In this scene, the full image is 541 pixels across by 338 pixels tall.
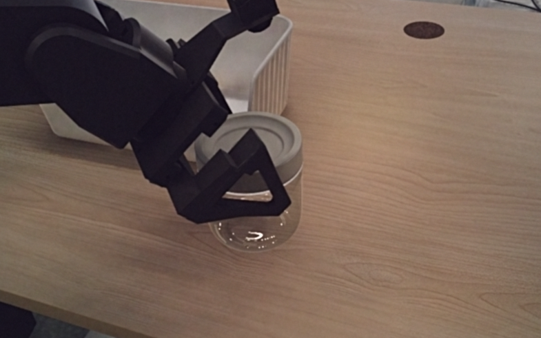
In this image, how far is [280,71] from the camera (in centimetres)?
59.8

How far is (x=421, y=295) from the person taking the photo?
1.478 ft

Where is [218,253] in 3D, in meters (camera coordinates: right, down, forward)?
(-0.040, 0.066, 0.494)

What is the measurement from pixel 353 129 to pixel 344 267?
184 millimetres

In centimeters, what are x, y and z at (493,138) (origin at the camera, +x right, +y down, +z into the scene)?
(20.8, -2.8, 59.5)

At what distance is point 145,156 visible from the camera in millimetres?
402

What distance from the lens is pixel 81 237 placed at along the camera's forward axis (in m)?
0.517

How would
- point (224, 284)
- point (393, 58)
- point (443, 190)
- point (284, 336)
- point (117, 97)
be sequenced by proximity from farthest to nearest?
point (393, 58), point (443, 190), point (224, 284), point (284, 336), point (117, 97)

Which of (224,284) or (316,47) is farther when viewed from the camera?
(316,47)

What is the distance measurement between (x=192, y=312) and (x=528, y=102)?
15.94 inches

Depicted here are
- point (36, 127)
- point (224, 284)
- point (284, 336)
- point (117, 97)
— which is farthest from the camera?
point (36, 127)

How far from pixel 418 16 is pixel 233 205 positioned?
50.0cm

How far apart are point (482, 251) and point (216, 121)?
236 millimetres

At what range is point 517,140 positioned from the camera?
0.590 meters

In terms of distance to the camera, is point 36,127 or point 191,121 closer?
point 191,121

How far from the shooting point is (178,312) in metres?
0.449

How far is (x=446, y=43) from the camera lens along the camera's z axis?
749mm

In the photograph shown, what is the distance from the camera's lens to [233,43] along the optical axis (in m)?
0.653

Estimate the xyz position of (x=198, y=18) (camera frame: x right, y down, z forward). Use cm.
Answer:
(-7.4, -15.5, 65.2)

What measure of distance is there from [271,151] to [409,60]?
1.051ft

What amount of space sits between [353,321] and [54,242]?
250mm

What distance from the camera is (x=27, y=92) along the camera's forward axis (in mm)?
350
